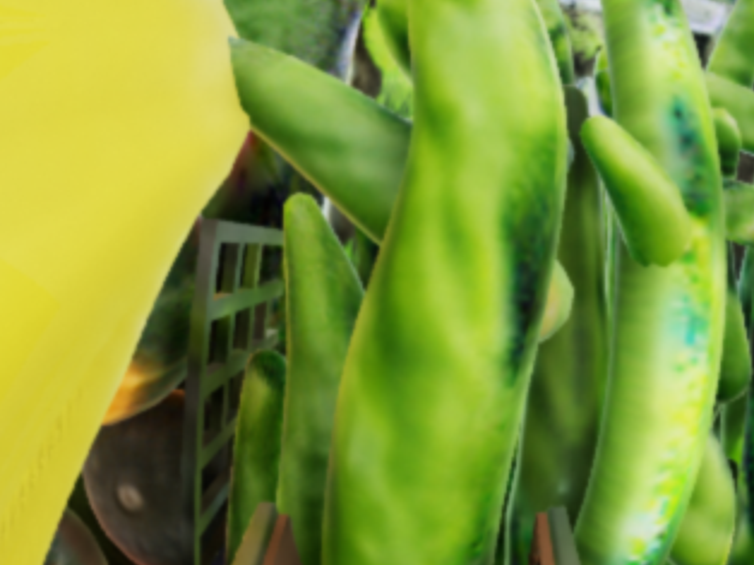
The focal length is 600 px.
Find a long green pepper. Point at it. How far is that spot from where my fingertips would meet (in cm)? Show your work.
Where the fingertips would meet: at (412, 552), depth ≈ 12.1 cm
Long green pepper: at (433, 409), depth ≈ 9.7 cm
Ahead = object depth - fingertip depth = 9.7 - 12.1 = -2.4 cm
Right of the fingertips ≈ 0.6 cm
Down from the fingertips ≈ -3.5 cm
Total distance = √(ahead² + right² + down²) = √((-2.4)² + 0.6² + (-3.5)²) = 4.3 cm
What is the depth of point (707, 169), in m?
0.11
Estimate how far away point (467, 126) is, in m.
0.10
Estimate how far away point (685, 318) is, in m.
0.11
